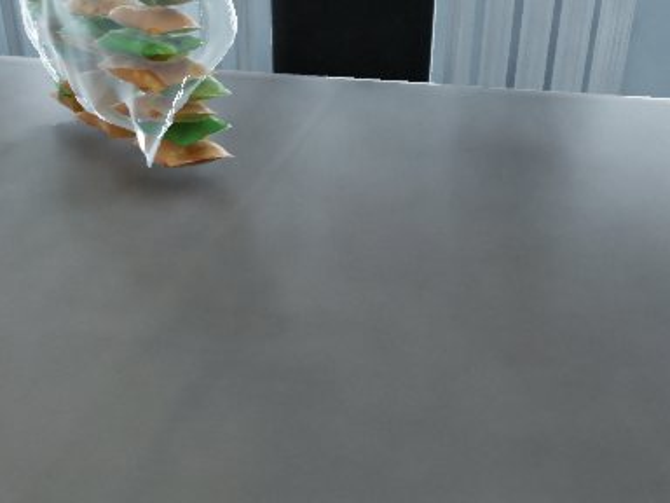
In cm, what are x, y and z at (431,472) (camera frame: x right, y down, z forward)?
(2.1, 4.9, 15.6)

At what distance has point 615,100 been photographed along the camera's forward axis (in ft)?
1.568

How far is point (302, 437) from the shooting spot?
0.547ft

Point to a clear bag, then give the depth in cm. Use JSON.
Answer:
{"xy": [98, 35], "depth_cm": 28.8}

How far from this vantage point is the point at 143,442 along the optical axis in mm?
165

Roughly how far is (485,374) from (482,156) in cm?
19.3

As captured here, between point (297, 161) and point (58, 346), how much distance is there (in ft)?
0.568

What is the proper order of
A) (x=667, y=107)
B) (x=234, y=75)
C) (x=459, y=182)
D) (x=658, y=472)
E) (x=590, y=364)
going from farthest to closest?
1. (x=234, y=75)
2. (x=667, y=107)
3. (x=459, y=182)
4. (x=590, y=364)
5. (x=658, y=472)

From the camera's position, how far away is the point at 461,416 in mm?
173

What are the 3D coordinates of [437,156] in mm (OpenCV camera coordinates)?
(52, -48, 360)

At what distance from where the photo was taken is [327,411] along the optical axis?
0.175 meters

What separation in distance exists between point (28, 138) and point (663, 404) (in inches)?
12.81

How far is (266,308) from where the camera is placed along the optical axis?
22.0 cm

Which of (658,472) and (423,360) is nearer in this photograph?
(658,472)

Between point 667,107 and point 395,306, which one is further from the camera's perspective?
point 667,107

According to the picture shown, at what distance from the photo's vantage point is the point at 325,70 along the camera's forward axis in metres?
0.660

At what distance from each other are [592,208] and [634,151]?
0.098 metres

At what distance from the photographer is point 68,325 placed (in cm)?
21.1
